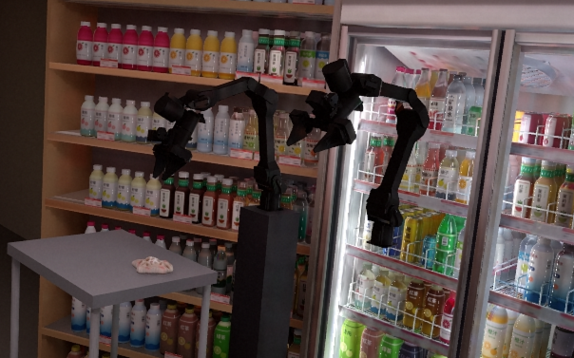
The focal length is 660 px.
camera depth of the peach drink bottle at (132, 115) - 2.82 m
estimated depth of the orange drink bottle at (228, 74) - 2.65 m
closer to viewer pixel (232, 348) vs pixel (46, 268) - pixel (46, 268)
